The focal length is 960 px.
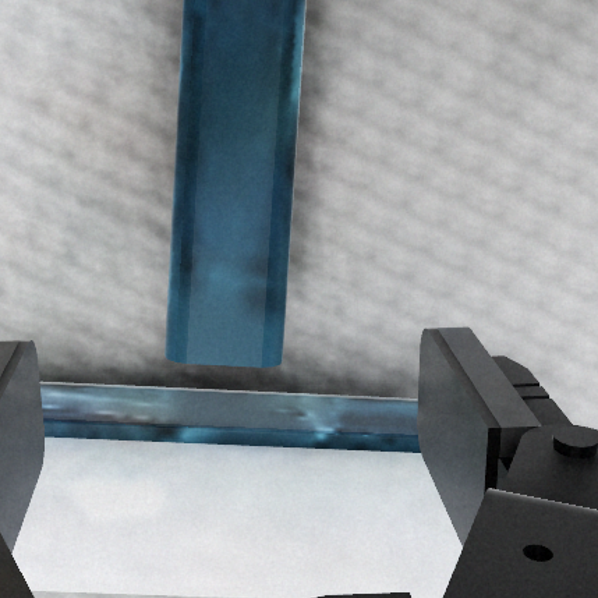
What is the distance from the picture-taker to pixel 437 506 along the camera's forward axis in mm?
217

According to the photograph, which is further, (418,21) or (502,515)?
(418,21)

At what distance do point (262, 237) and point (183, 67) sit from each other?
0.132ft

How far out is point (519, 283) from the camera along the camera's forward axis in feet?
0.822

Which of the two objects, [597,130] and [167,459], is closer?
[167,459]

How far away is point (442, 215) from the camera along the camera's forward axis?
243 mm

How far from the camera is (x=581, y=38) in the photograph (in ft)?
0.760

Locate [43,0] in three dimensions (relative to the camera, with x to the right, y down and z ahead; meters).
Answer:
(-0.059, -0.069, 0.217)

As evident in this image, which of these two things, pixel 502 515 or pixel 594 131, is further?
pixel 594 131

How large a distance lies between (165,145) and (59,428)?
0.235ft

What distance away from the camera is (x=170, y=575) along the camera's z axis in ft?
0.692

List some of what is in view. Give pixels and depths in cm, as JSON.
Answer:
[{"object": "lint roller", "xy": [244, 223], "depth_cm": 20.7}]

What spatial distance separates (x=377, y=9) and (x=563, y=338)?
98 millimetres

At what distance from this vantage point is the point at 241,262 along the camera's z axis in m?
0.209

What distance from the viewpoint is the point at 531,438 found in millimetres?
114

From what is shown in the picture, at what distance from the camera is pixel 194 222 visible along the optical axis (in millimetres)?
206

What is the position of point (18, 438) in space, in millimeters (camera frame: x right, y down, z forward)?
(-40, 20, 136)
